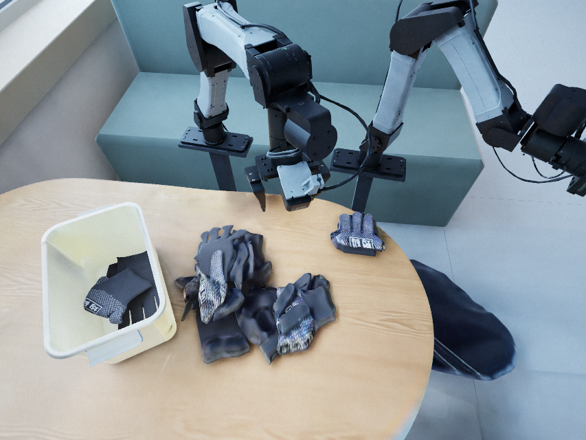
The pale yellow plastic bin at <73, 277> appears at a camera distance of 0.672 m.
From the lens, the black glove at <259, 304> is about 0.682 m away.
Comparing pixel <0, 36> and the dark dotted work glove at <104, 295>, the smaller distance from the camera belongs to the dark dotted work glove at <104, 295>.
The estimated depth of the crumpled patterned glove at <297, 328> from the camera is 0.661 m.
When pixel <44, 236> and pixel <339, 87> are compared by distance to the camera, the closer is pixel <44, 236>.
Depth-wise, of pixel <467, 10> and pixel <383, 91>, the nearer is pixel <467, 10>.
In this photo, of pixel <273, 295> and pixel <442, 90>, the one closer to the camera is pixel <273, 295>.
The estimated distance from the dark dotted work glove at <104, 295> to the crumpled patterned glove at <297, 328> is 0.390 m.
